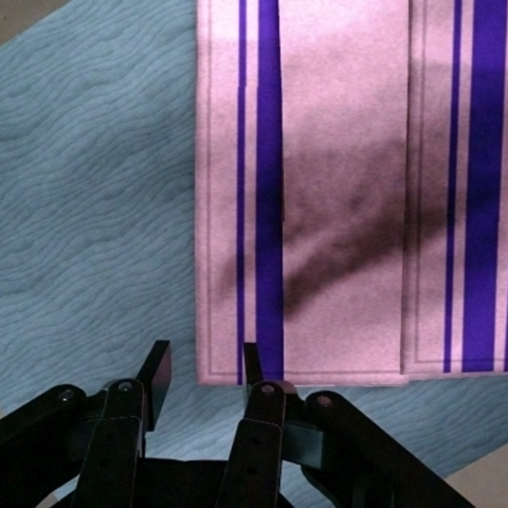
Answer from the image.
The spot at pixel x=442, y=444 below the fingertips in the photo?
Yes.
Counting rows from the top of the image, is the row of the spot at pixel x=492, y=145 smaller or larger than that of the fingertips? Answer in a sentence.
The row number is smaller for the spot at pixel x=492, y=145.
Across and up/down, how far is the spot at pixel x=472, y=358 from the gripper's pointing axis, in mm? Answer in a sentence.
The in-plane displacement from the gripper axis to the spot at pixel x=472, y=358 amounts to 149mm right and 11mm down.
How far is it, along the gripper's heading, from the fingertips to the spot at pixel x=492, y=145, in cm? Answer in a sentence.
Along where the gripper points, the separation between its tips and the spot at pixel x=492, y=145 is 4.3cm.
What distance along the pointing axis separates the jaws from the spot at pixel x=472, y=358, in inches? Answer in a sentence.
Along where the gripper points, the separation between its tips and the spot at pixel x=472, y=358 is 1.0in.
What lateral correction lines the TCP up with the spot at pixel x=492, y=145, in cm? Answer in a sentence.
Measured left/right from the fingertips, the spot at pixel x=492, y=145 sits 15.6cm right.
